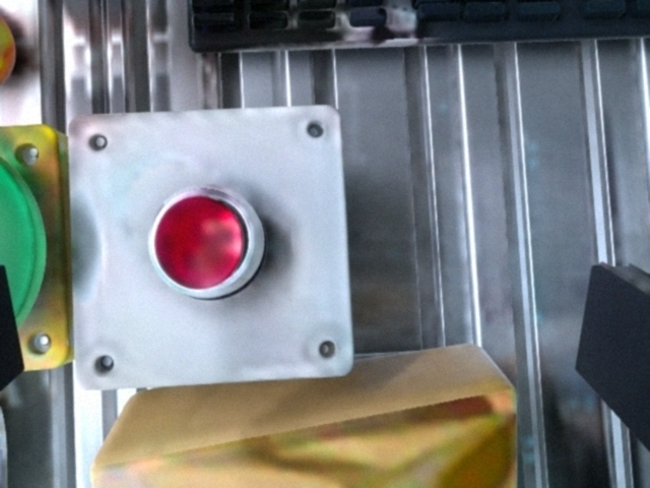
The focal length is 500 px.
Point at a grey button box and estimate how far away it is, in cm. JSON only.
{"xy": [257, 200], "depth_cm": 13.4}
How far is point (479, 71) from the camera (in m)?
0.220
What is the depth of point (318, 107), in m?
0.135
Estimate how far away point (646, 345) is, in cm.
6.8
